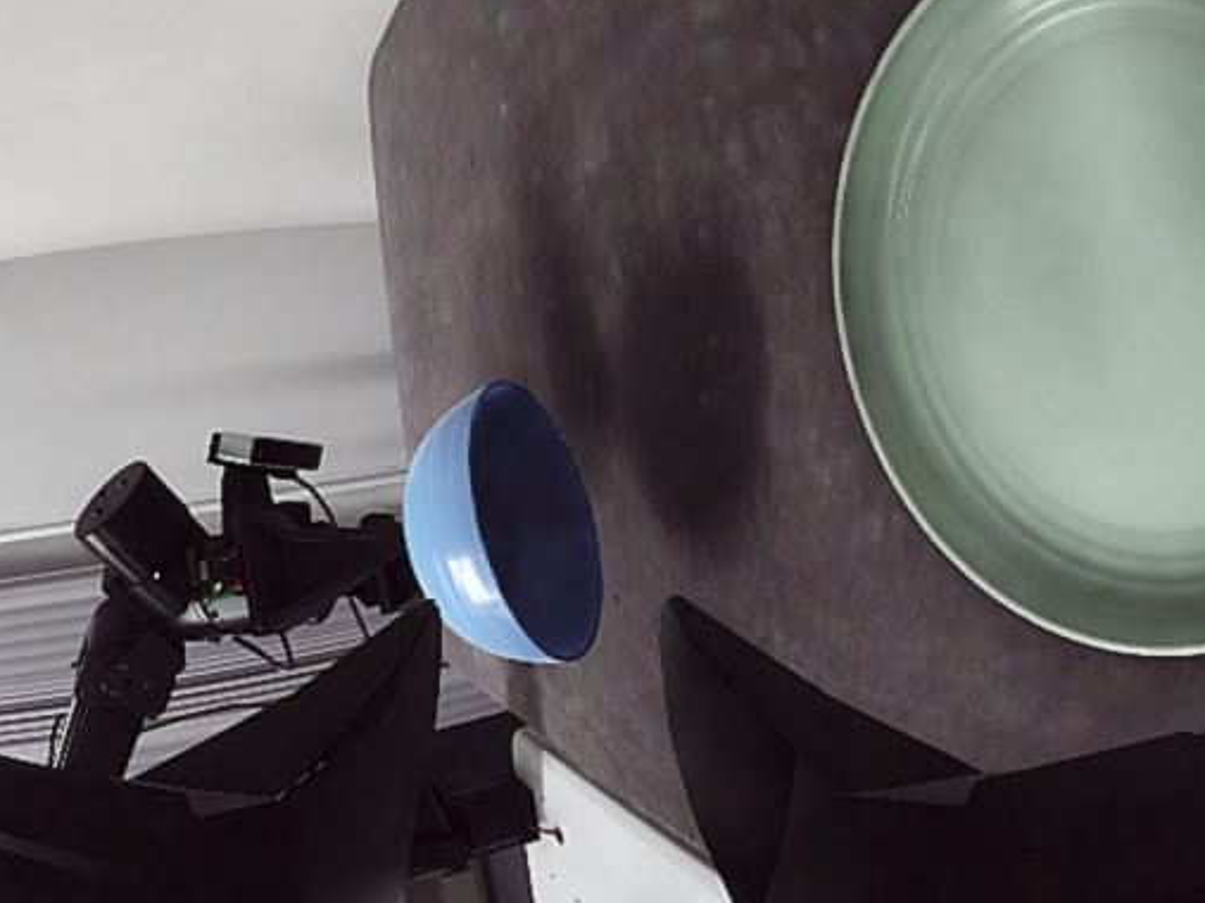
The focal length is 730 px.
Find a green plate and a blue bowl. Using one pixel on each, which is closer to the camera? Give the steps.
Green plate: pixel (1189, 414), depth ≈ 13.8 cm
Blue bowl: pixel (516, 535), depth ≈ 39.7 cm
Comparison: 13.8 < 39.7
Closer to the camera: green plate
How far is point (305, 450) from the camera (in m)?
0.434
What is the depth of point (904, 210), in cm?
21.4
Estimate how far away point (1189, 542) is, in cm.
13.9
